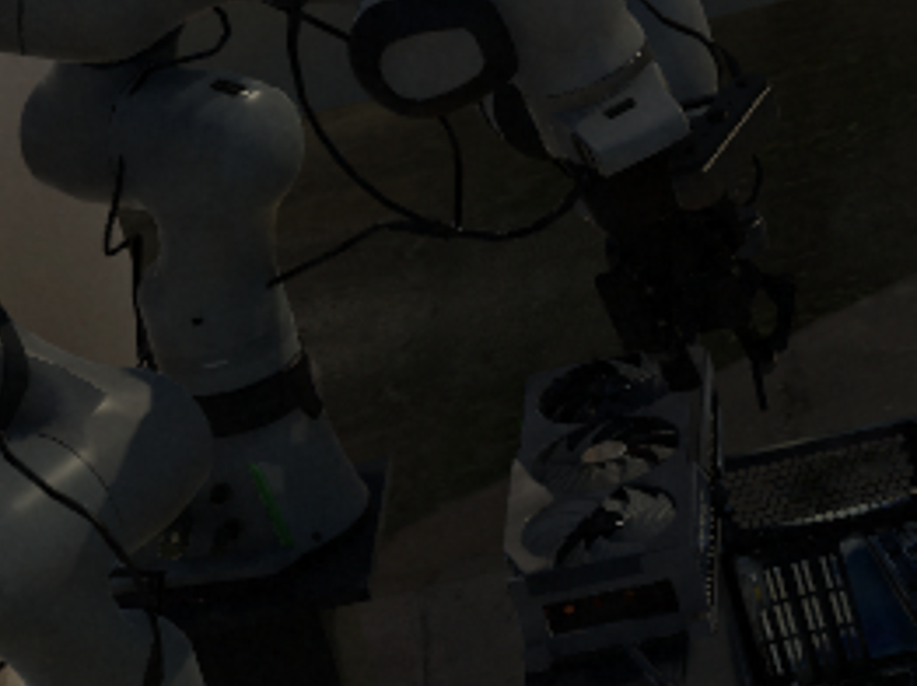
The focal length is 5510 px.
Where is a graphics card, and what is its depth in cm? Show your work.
Pixel: (575, 519)
Endpoints: (508, 511), (713, 511)
Size in pixels = 713 - 508 = 205 px
Actual size: about 13.9 cm
Depth = focal length * actual size / size in pixels = 5510 * 13.9 / 205 = 373.6 cm
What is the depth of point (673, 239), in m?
3.591
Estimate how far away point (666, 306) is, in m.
3.588
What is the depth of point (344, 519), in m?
4.260
